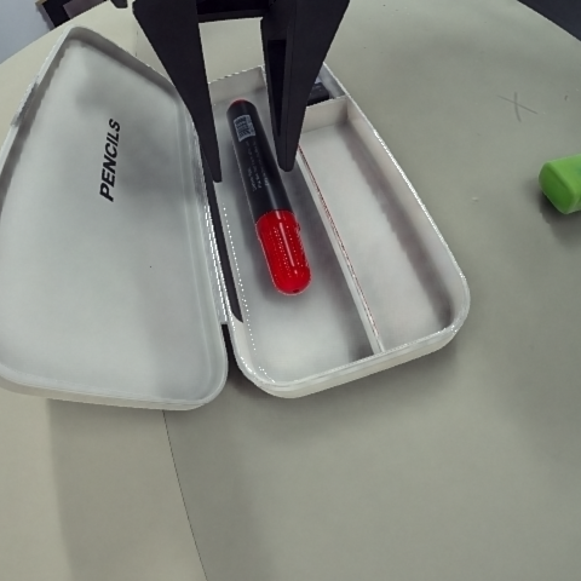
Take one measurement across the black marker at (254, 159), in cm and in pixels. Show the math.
True span ≈ 1.8 cm
Edges: (238, 165), (273, 154)
Span in the image = √((273 − 238)² + (165 − 154)²) = 37 px
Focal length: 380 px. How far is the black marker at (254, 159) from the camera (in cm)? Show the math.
Distance from the camera = focal length × true span ÷ span in the image = 380 × 1.8 ÷ 37 = 18.5 cm
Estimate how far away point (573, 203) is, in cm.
13.9
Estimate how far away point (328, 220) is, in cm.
15.1
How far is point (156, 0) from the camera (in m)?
0.088
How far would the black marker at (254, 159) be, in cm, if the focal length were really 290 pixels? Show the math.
Distance from the camera = focal length × true span ÷ span in the image = 290 × 1.8 ÷ 37 = 14.1 cm
